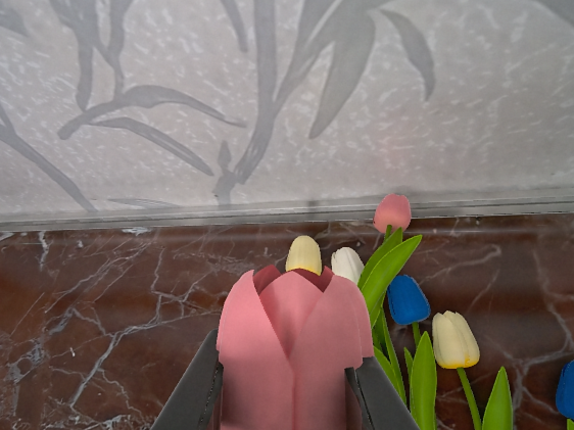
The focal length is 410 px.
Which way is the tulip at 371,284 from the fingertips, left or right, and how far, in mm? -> Right: 75 mm
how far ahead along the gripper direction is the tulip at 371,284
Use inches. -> 7.1 in
